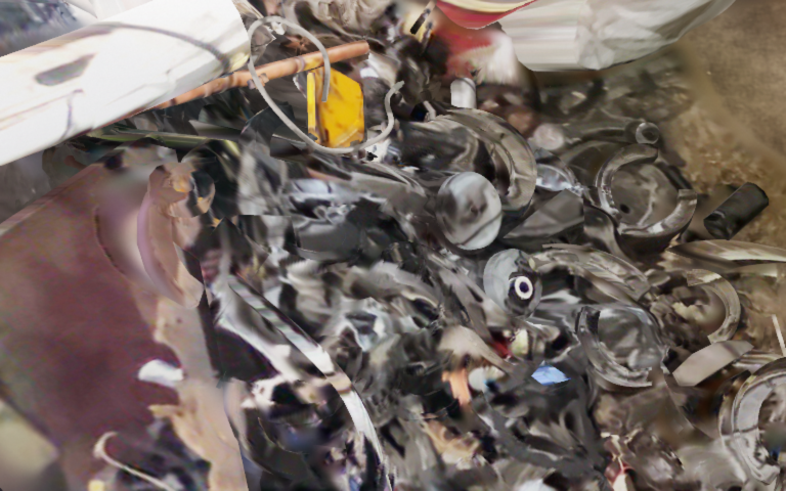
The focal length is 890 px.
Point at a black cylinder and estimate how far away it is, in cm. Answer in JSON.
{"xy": [756, 199], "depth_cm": 103.5}
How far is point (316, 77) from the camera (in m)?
1.041
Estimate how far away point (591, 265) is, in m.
0.992
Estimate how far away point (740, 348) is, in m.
0.940
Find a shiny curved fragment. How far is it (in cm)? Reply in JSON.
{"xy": [675, 226], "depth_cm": 103.2}
